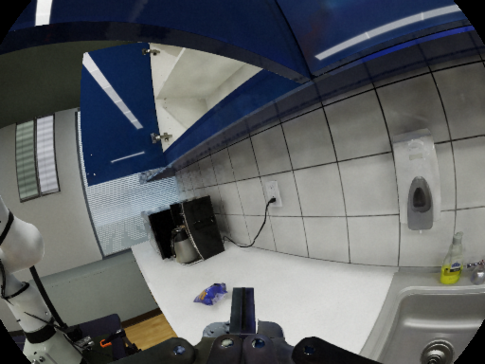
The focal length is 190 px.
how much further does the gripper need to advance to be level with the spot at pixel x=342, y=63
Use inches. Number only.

5.5

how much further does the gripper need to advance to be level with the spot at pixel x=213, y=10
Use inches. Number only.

2.5

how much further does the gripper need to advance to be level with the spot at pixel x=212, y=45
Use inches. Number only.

2.5

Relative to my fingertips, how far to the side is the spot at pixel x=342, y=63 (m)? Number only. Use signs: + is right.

0.149

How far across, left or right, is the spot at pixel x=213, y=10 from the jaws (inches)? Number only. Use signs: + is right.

-1.2

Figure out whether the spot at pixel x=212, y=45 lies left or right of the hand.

left

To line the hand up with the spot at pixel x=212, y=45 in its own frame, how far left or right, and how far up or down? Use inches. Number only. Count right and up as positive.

-1.1, 7.7

